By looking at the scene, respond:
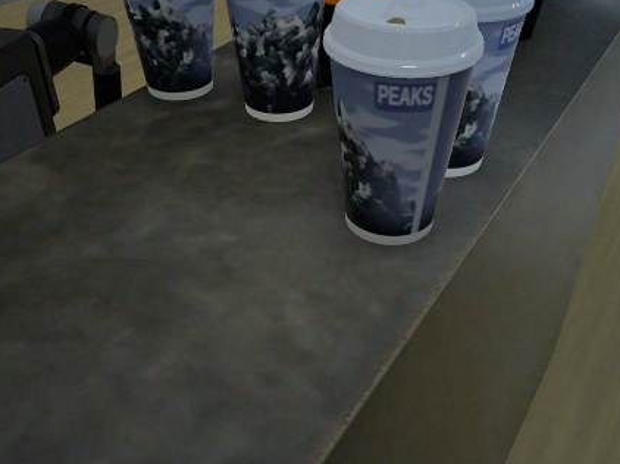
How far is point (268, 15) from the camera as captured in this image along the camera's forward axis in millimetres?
505

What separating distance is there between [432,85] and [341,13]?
2.49 inches

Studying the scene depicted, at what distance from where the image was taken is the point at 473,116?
0.465 metres

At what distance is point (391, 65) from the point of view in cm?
34.6

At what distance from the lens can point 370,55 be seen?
1.148 feet

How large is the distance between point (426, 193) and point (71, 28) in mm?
1038

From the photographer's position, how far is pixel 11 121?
3.401 ft

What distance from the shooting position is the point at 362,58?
351 millimetres

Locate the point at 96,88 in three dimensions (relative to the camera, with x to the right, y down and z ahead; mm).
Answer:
(-431, -290, 1351)

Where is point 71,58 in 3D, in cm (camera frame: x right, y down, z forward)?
(-44.1, -32.2, 123.8)

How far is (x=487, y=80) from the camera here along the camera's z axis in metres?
0.447

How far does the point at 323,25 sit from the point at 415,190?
245mm

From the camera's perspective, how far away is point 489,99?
461 mm

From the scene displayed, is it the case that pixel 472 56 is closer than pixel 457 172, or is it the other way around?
pixel 472 56

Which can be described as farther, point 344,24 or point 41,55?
point 41,55

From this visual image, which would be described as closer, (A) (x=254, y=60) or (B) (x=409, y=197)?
(B) (x=409, y=197)

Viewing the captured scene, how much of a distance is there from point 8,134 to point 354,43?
84.0cm
